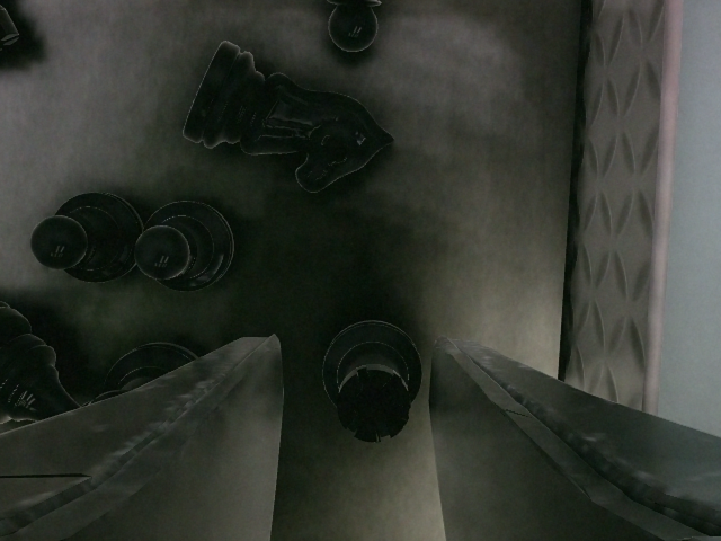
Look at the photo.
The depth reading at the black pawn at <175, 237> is 5 in.
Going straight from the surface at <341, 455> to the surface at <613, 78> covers 3 in.
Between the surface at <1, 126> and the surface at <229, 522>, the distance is 4 in.
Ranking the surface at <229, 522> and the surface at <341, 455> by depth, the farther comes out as the surface at <341, 455>.
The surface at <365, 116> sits 5 in from the camera.
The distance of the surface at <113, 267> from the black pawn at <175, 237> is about 1 in.
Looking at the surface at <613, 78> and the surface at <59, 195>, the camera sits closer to the surface at <613, 78>.
